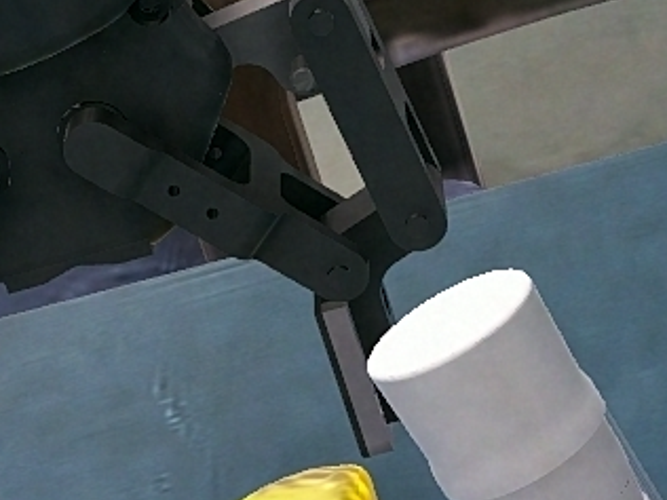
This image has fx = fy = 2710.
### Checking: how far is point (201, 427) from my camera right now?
approximately 73.8 cm

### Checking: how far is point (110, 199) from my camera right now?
approximately 53.8 cm

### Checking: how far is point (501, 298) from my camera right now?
approximately 29.7 cm

